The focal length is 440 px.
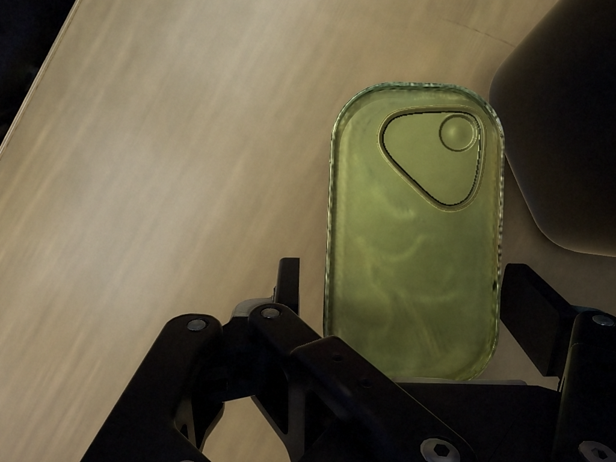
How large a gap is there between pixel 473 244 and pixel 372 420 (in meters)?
0.087

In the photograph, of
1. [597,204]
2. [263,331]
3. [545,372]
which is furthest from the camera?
[597,204]

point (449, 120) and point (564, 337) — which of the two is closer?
point (564, 337)

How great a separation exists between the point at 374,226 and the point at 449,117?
0.044 m

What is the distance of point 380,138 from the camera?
145 mm

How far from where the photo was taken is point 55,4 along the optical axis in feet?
3.477

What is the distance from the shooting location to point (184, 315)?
0.372ft

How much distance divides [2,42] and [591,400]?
1342mm

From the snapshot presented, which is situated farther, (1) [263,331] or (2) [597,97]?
(2) [597,97]

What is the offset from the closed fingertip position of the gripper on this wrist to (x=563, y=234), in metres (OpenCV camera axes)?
(0.080, -0.015, 0.027)

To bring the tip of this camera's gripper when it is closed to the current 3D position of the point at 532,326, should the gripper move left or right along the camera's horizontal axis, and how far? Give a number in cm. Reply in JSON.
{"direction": "right", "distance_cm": 3.7}

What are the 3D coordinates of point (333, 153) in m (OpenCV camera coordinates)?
(0.008, -0.025, 0.144)

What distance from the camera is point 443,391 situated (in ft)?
0.301

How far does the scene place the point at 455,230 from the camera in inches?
5.75

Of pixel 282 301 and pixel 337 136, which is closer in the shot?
pixel 282 301

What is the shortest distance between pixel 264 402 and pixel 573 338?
7.9cm

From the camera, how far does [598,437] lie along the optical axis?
7.3 cm

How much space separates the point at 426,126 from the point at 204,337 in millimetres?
96

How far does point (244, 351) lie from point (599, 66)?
13.3 cm

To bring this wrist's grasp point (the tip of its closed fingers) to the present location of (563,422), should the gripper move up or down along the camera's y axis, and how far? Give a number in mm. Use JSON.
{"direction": "down", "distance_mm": 17}

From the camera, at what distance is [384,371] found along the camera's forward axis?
0.477 feet

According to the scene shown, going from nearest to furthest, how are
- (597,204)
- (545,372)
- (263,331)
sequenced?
(263,331)
(545,372)
(597,204)

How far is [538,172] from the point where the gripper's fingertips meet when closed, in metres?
0.082

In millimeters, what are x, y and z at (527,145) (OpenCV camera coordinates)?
(95, -37, 193)

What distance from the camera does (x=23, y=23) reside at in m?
1.060

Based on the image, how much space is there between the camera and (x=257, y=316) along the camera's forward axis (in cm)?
11.5

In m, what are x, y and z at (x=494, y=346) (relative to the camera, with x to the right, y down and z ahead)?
(0.060, 0.037, 0.143)
